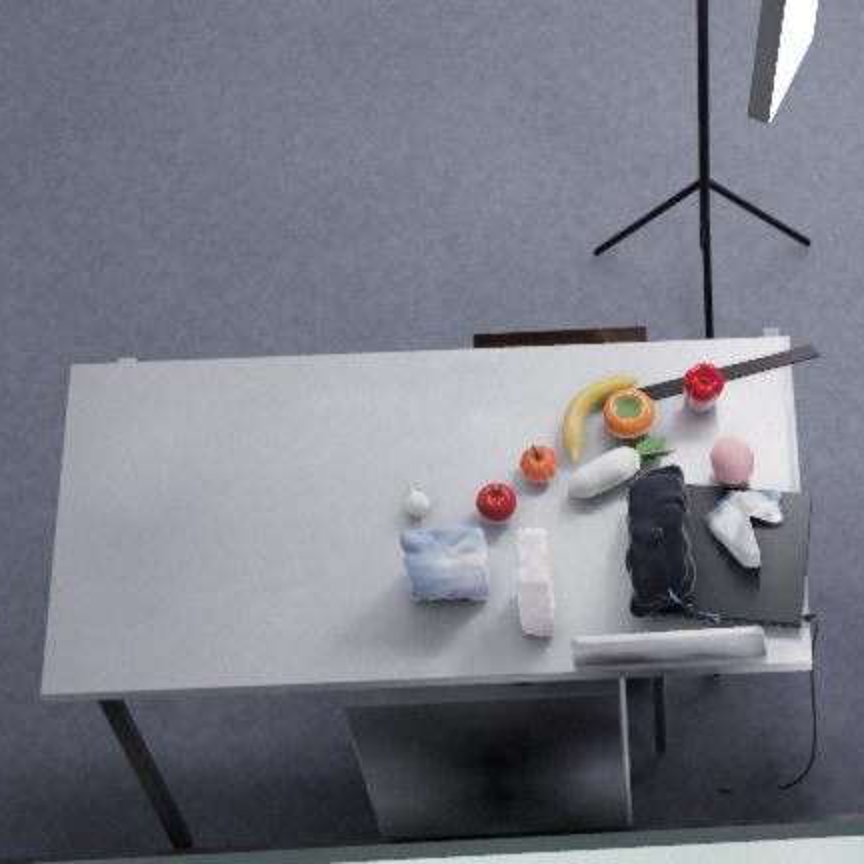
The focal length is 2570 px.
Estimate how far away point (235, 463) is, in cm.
419.2
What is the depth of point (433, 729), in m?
4.145
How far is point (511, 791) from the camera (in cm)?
439.3
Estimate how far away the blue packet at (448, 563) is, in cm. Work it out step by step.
Actual size ~ 13.2 cm
Edge pixels: (404, 563), (489, 563)
Size in pixels = 489 - 404 = 85 px
Depth = focal length * actual size / size in pixels = 2570 * 13.2 / 85 = 399.1 cm
